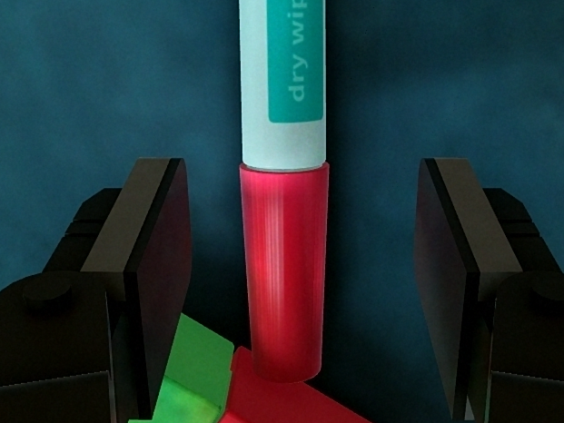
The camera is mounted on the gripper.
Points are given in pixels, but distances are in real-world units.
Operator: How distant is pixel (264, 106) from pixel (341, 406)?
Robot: About 7.5 centimetres.
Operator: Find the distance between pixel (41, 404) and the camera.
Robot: About 6.7 centimetres.
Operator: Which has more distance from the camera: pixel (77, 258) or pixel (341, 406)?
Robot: Pixel (341, 406).
